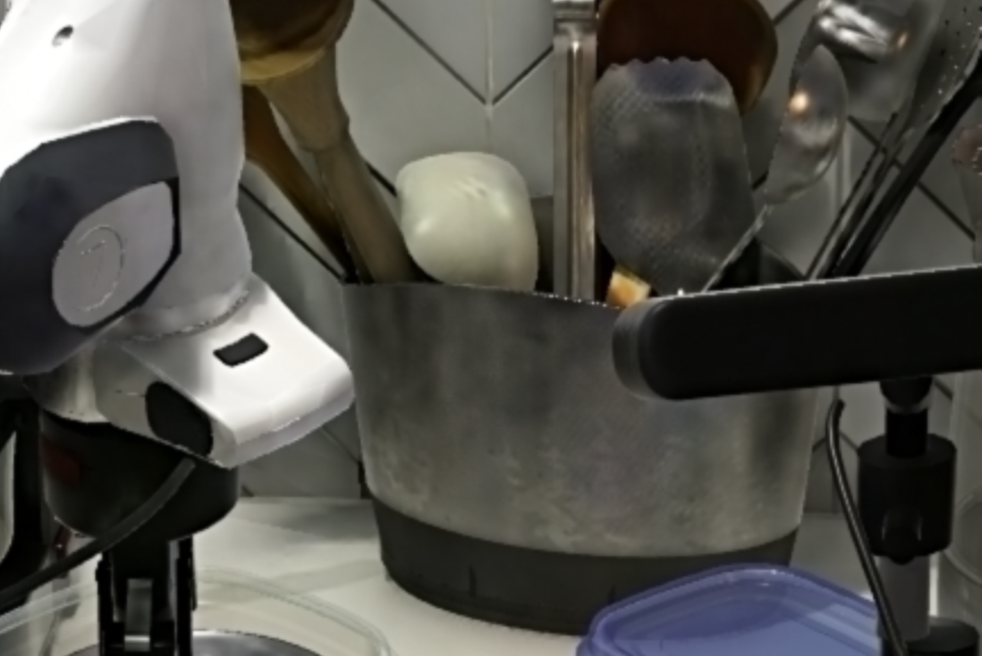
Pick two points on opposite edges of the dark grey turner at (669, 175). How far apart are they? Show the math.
Physical size ≈ 6.7 cm
Edges: (592, 185), (747, 166)
Apparent size = √((747 − 592)² + (185 − 166)²) = 156 px
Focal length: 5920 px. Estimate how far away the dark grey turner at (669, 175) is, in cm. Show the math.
Distance = focal length × physical size / apparent size = 5920 × 6.7 / 156 = 254.3 cm
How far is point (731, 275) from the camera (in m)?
2.506
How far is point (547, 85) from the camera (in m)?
2.529
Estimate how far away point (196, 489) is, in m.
2.198
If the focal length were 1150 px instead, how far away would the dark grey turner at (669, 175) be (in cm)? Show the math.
Distance = focal length × physical size / apparent size = 1150 × 6.7 / 156 = 49.4 cm
